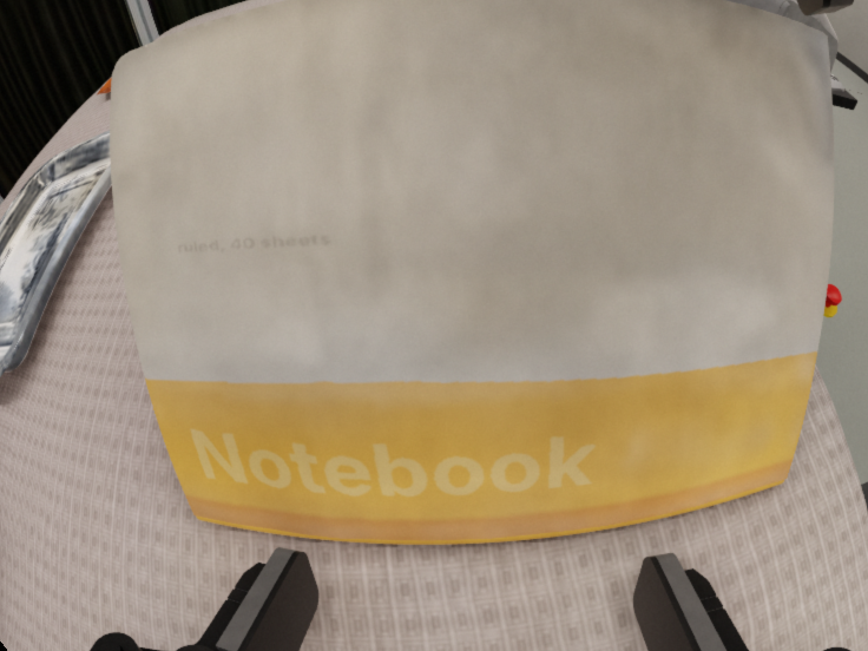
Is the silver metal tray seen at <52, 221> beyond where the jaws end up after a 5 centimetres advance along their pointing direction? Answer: Yes
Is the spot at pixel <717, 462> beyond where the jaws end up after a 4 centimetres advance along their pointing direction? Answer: No
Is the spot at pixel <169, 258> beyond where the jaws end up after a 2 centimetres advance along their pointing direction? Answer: No
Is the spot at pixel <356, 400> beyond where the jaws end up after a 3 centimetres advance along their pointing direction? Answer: No
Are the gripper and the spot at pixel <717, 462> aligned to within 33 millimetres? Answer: No
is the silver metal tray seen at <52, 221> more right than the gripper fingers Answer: No
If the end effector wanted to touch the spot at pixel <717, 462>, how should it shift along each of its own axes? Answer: Right 7.3 centimetres, up 1.9 centimetres, forward 1.8 centimetres
